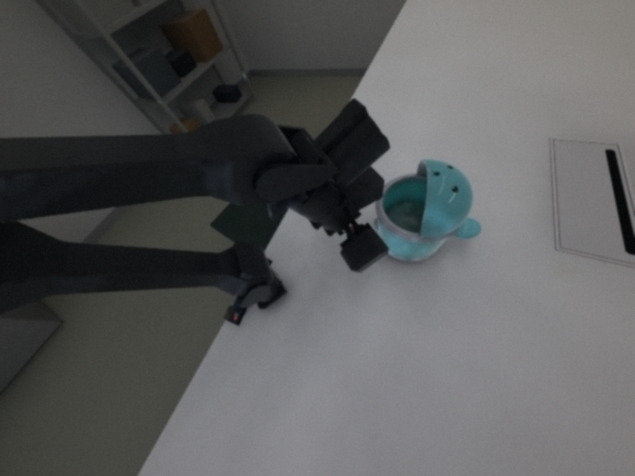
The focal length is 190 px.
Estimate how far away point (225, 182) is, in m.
0.154
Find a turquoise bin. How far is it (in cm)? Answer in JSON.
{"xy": [427, 207], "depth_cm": 27.6}
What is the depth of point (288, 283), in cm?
44.6
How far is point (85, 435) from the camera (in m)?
1.042
